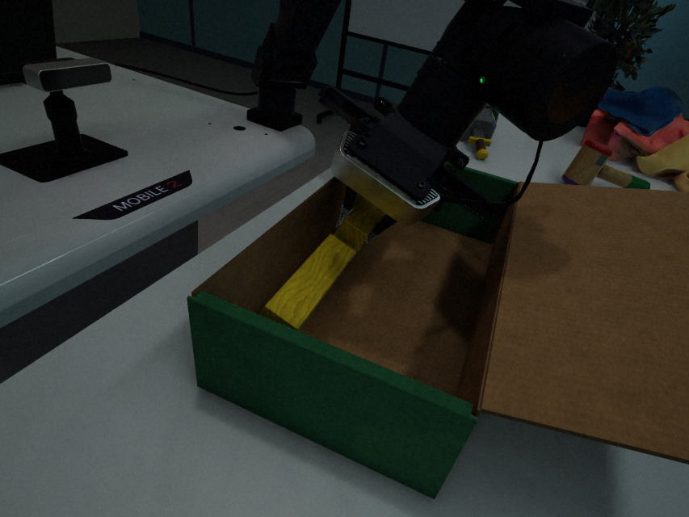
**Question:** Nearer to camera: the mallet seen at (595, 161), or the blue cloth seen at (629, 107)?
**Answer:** Going with the mallet.

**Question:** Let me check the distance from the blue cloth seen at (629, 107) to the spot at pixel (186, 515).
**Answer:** I get 0.991 meters.

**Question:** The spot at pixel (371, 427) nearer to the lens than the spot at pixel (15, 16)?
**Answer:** yes

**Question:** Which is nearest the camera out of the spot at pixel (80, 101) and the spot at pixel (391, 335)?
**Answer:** Pretty sure it's the spot at pixel (391, 335).

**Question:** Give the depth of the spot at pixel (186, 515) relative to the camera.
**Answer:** Somewhere near 0.217 meters.

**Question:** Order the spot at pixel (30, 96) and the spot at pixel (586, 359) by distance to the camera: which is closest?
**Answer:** The spot at pixel (586, 359) is closer.

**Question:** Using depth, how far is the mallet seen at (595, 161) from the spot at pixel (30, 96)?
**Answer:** Approximately 0.865 meters.

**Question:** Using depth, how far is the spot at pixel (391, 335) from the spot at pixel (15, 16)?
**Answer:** approx 0.723 meters

